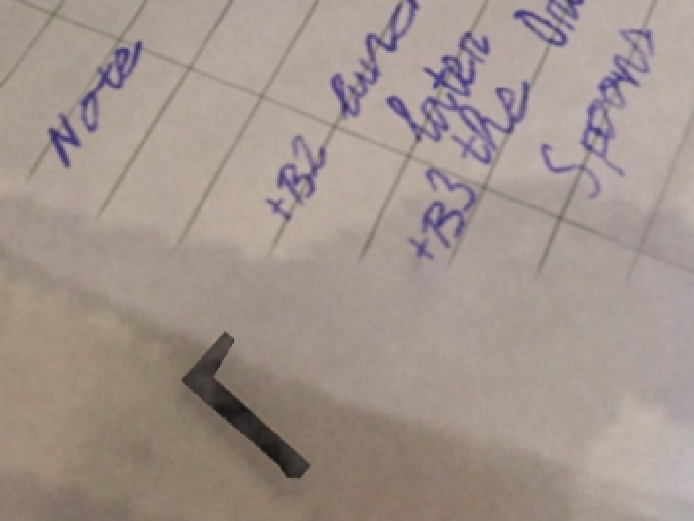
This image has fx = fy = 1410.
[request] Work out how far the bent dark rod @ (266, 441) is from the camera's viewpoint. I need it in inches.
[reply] 4.3 inches, roughly.
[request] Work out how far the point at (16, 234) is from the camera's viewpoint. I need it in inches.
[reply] 4.6 inches, roughly.
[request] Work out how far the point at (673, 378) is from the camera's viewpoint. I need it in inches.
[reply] 4.4 inches, roughly.
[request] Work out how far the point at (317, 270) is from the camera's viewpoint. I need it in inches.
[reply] 4.5 inches, roughly.
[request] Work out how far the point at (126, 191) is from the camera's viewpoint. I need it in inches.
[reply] 4.6 inches, roughly.
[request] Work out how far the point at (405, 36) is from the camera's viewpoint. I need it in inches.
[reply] 4.9 inches, roughly.
